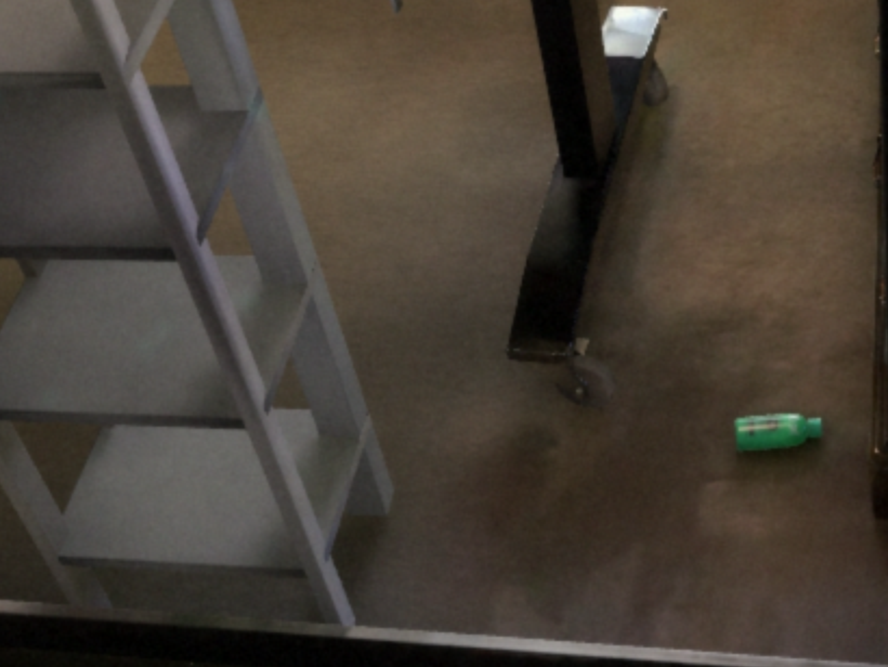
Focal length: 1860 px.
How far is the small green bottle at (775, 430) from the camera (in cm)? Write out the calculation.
True size ≈ 9.6 cm
Edge pixels: (736, 434), (820, 427)
Size in pixels = √((820 − 736)² + (434 − 427)²) = 84 px
Depth = focal length × true size ÷ size in pixels = 1860 × 9.6 ÷ 84 = 212.6 cm
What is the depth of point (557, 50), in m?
2.14
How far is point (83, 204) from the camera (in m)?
1.64
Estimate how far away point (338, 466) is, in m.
2.02
